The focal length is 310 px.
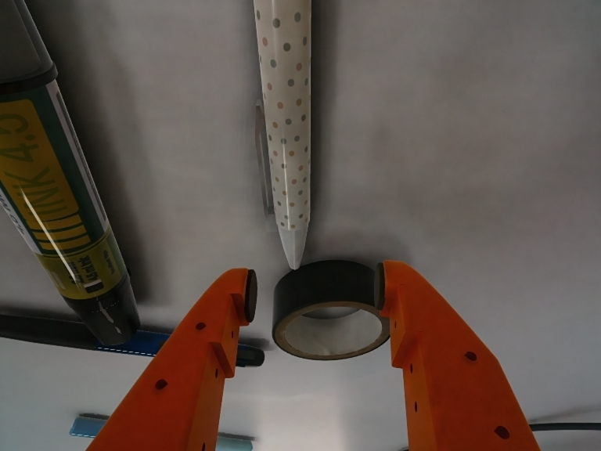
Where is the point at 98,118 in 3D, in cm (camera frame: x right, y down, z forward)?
(-5.0, -2.7, 7.8)

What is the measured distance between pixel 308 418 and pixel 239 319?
22.9cm

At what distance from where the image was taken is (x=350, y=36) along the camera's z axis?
68mm

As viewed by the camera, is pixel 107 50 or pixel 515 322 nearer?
pixel 107 50

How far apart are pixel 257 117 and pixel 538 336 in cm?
18.7

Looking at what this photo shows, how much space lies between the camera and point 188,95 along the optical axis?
0.245 feet

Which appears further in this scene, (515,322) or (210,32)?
(515,322)

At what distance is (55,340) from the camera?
0.427 ft

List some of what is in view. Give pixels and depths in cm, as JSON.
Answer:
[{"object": "tape", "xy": [318, 336], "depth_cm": 13.9}, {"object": "white pen", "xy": [291, 113], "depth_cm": 6.8}]

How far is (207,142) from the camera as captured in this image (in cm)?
8.3

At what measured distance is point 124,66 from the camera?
7.0 cm

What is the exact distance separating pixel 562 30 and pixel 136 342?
176 mm

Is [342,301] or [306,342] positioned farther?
[306,342]

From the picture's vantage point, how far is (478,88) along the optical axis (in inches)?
3.01

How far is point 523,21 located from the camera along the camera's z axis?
0.220 ft

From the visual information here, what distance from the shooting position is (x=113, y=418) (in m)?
0.04

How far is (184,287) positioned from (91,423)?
0.18m

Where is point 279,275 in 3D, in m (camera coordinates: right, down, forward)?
(-0.008, 0.020, 0.123)
